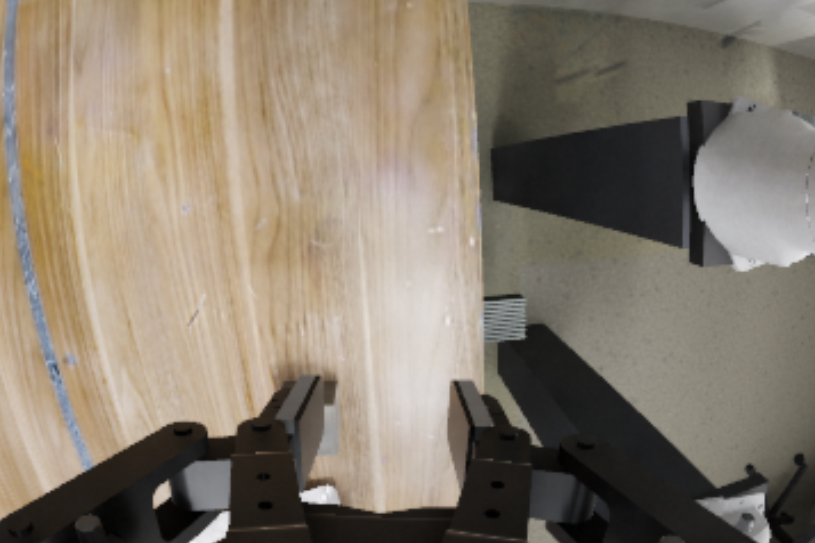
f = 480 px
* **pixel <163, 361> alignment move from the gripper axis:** Left 23.2 cm, then down 8.5 cm
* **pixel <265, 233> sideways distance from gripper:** Left 11.4 cm
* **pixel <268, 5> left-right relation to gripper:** Left
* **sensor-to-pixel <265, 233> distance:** 41.8 cm
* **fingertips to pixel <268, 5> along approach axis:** 26.8 cm
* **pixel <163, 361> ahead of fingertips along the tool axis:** 28.3 cm
